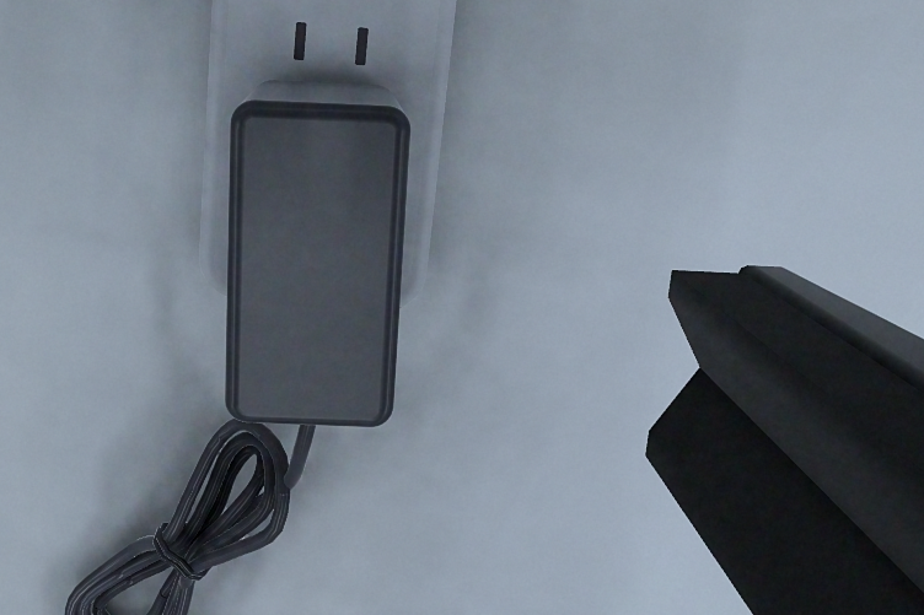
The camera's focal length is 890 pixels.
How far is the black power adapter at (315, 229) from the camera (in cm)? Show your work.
Actual size ~ 6.1 cm
Endpoints: (308, 424), (322, 82)
Size in pixels = sqrt((322 - 308)**2 + (424 - 82)**2) = 342 px
Depth = focal length * actual size / size in pixels = 890 * 6.1 / 342 = 15.9 cm
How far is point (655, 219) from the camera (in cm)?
22.4
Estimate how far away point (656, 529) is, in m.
0.242
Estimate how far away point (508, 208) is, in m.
0.223
